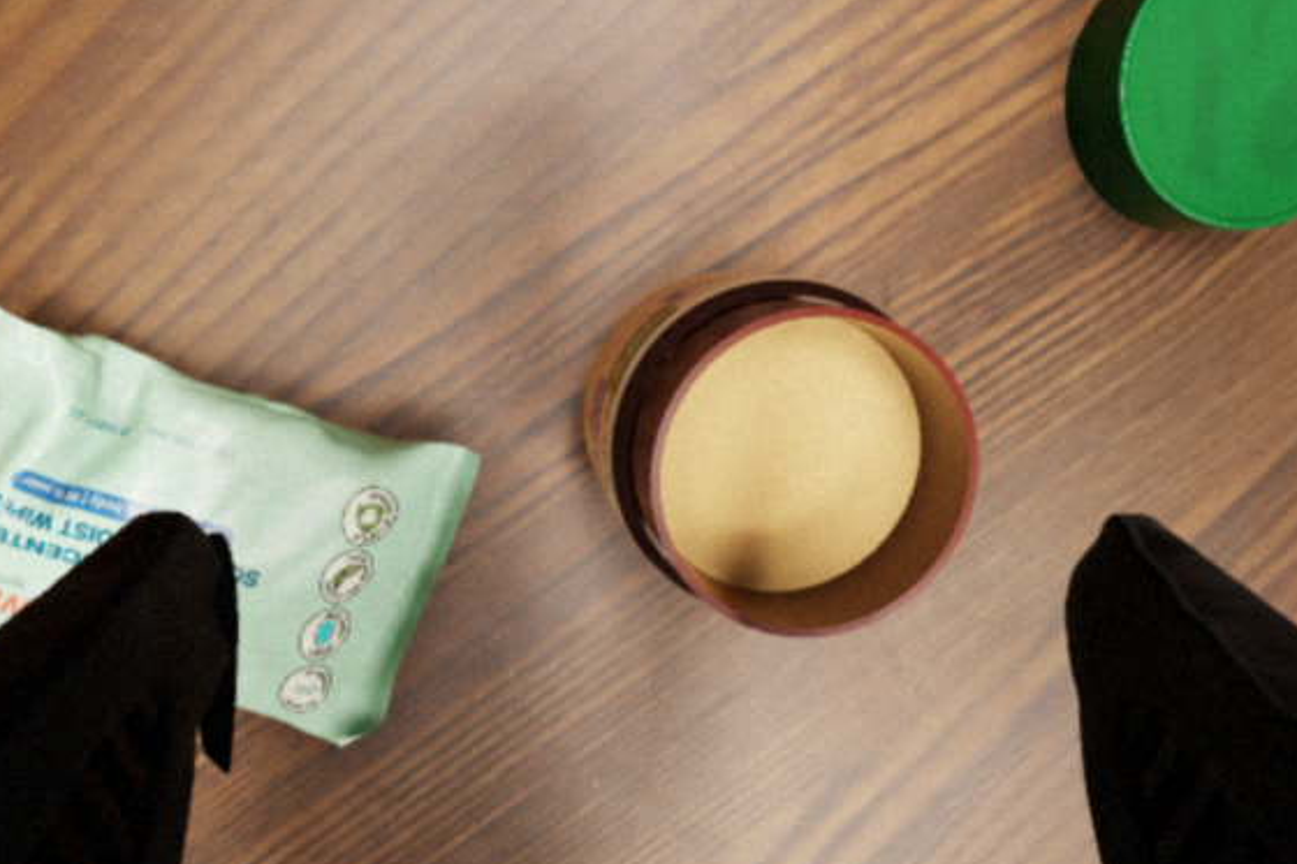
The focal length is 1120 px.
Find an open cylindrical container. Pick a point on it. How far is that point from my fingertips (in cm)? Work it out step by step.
Where the fingertips would meet: pixel (635, 568), depth ≈ 10.3 cm
Open cylindrical container: pixel (818, 445), depth ≈ 21.7 cm
Forward = object depth - fingertip depth = 21.7 - 10.3 = 11.4 cm
Right of the fingertips ≈ 3.9 cm
Down from the fingertips ≈ -1.2 cm
Total distance = √(forward² + right² + down²) = √(11.4² + 3.9² + (-1.2)²) = 12.1 cm
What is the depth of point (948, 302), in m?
0.279
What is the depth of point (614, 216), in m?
0.265
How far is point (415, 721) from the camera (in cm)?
28.2
